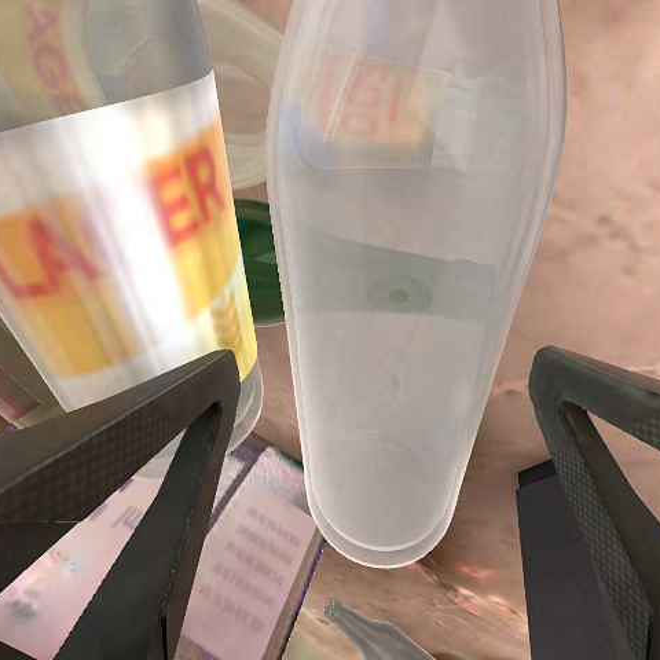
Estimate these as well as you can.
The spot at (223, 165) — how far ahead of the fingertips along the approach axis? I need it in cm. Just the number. 4.1
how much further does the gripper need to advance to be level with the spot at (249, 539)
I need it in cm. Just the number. 5.9
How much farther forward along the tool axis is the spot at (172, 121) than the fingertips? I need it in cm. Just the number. 2.2
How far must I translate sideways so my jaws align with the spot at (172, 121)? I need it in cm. left 5.3
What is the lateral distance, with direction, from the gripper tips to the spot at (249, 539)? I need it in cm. left 9.4
